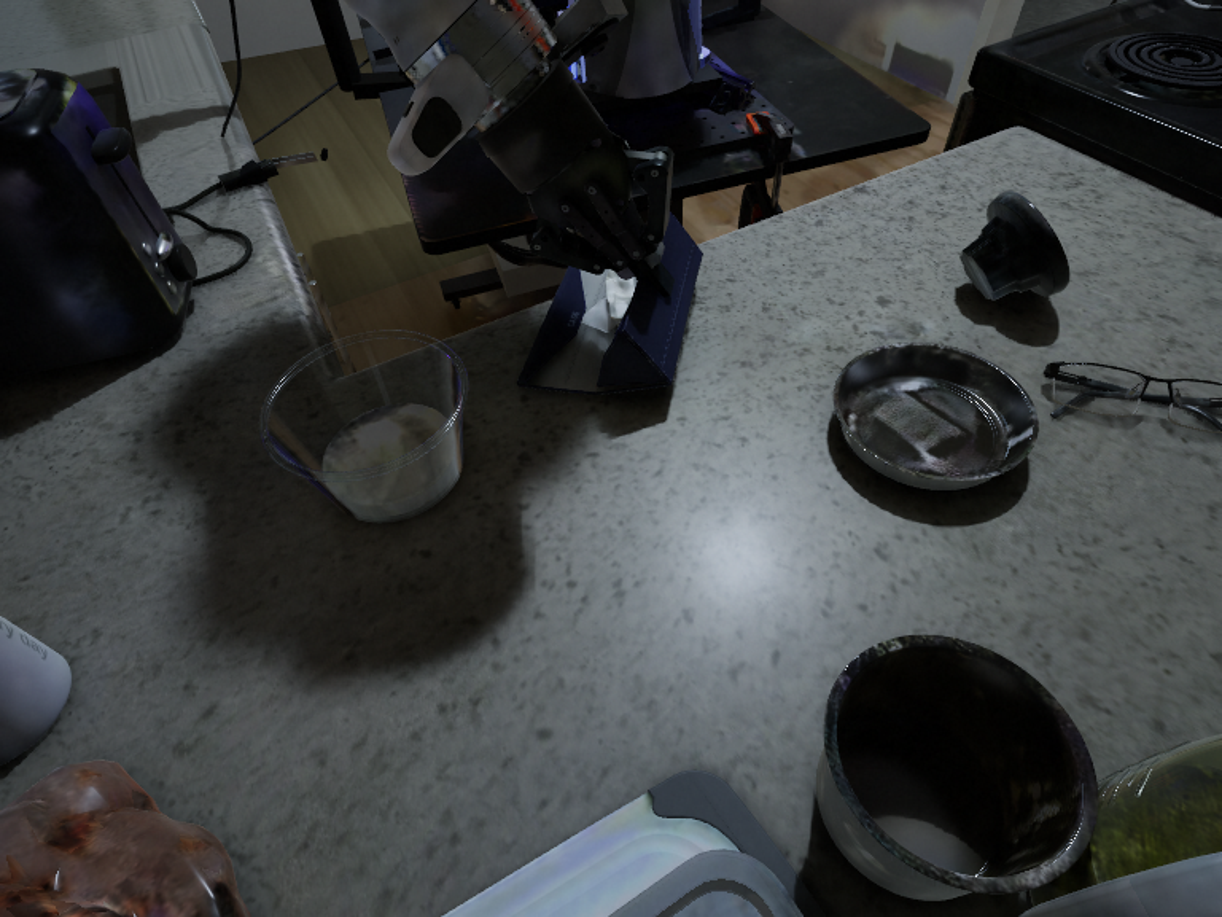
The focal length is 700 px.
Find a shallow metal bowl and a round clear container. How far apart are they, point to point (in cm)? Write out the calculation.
Shallow metal bowl: at (926, 416), depth ≈ 50.8 cm
Round clear container: at (377, 435), depth ≈ 50.6 cm
Offset in the image plane ≈ 39.8 cm
Depth offset = 50.8 - 50.6 = 0.2 cm
Total distance = √(offset in the image plane² + depth offset²) = √(39.8² + 0.2²) = 39.8 cm
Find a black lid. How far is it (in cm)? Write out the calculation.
Pixel: (995, 268)
Edge pixels: (985, 226), (1052, 294)
Size in pixels = √((1052 - 985)² + (294 - 226)²) = 95 px
Physical size ≈ 7.6 cm
Distance from the camera = focal length × physical size / size in pixels = 700 × 7.6 / 95 = 56.0 cm
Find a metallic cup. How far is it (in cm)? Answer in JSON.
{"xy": [915, 720], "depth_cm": 37.3}
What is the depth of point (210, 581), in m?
0.455
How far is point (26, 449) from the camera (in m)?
0.542
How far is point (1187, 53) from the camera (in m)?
0.765
